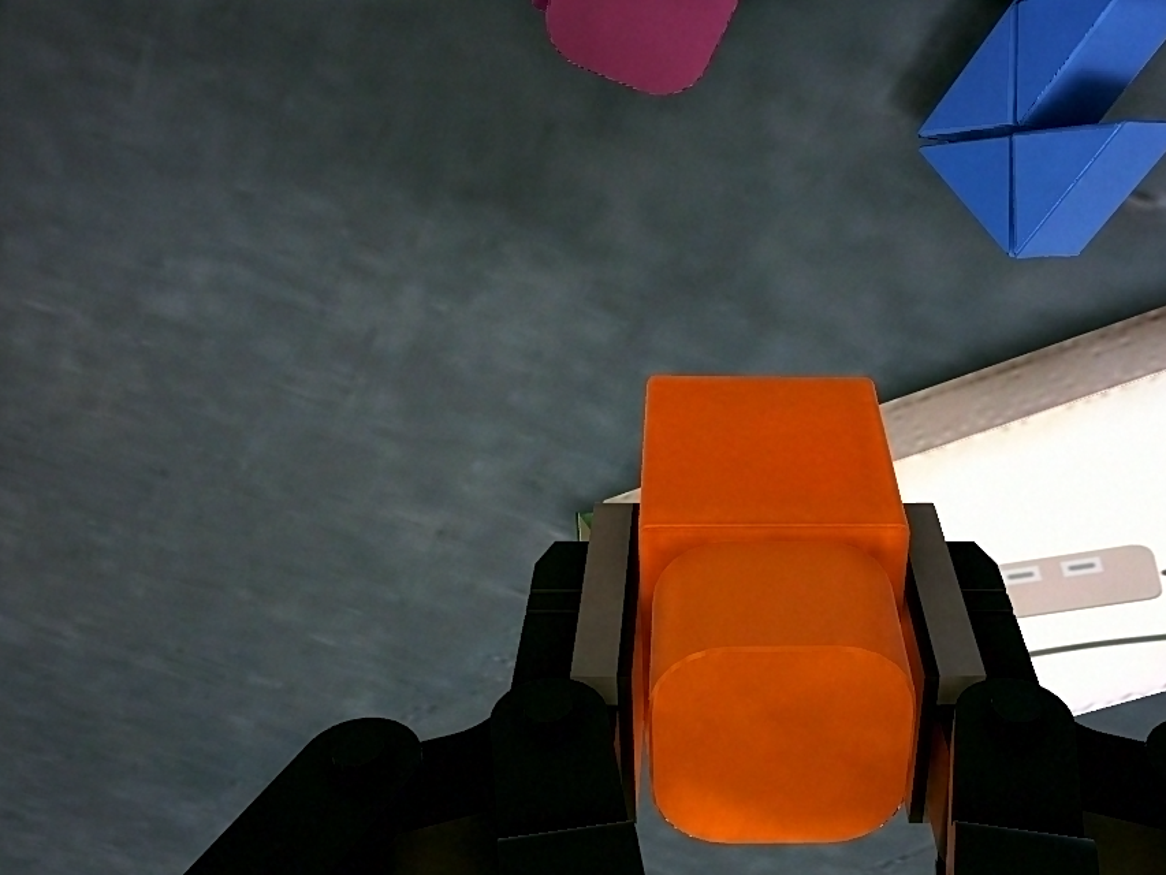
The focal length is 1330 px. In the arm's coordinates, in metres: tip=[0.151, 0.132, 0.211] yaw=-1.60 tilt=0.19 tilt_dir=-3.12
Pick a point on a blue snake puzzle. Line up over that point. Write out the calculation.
Blue snake puzzle: at (1043, 69)
Spot straight below the gripper: (734, 117)
Error right in the image: about 0.054 m
Error up in the image: about 0.023 m
Image right, in the arm's axes = (cos(yaw), sin(yaw)) = (cos(-1.60), sin(-1.60)) = (-0.029, -1.000)
Image up, in the arm's axes = (-sin(yaw), cos(yaw)) = (1.000, -0.029)
Move = error right * image right + error up * image up = 0.054 * (-0.029, -1.000) + 0.023 * (1.000, -0.029) = (0.021, -0.055) m
Target = tip + move = (0.151, 0.132) + (0.021, -0.055) = (0.172, 0.077) m
Length of the move = sqrt(0.021^2 + (-0.055)^2) = 0.059 m
Lined up before moving (within 0.02 m)? 0.059 >= 0.02, so no
